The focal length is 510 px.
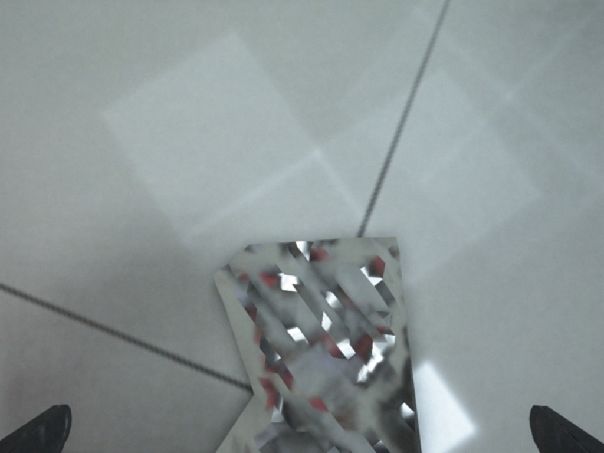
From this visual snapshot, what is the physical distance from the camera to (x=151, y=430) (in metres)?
0.182

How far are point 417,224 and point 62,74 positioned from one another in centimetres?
15.4

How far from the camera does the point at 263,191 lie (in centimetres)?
19.9

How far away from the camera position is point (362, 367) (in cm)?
16.9

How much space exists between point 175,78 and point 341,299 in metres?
0.110

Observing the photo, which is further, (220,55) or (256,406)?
(220,55)

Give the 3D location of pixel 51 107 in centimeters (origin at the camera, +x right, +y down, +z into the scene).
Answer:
(-10.0, -4.8, 20.5)

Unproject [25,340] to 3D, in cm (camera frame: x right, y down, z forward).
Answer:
(-10.1, 4.2, 18.8)

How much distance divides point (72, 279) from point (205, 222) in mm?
54

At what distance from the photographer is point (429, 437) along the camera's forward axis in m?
0.181

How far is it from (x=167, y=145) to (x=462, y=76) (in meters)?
0.121

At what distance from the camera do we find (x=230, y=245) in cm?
19.5

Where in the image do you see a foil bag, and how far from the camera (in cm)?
(302, 310), 17.5 cm

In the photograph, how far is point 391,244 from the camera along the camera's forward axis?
0.613 ft

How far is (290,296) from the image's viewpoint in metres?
0.173

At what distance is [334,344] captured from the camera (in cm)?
17.3

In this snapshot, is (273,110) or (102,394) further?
(273,110)
